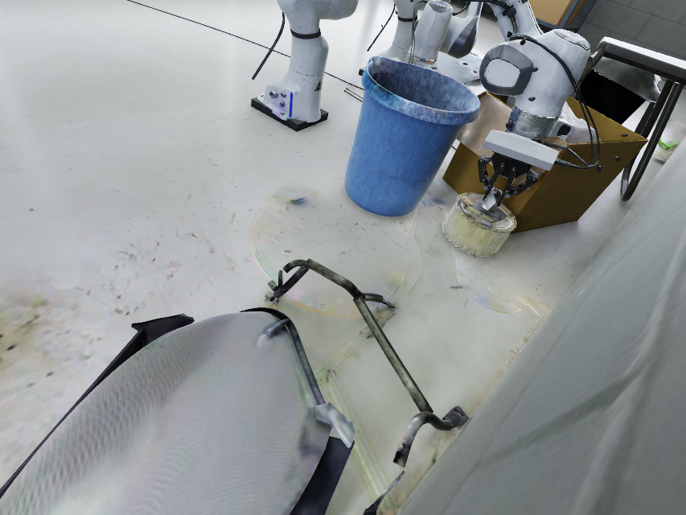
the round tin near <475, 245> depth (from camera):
91.0 cm
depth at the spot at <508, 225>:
90.9 cm
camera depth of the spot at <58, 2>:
148.6 cm
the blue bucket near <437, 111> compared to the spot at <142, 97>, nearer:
the blue bucket near <437, 111>
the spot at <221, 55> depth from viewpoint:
148.3 cm
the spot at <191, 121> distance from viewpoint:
106.4 cm
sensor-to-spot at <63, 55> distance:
117.1 cm
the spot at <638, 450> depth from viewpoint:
14.8 cm
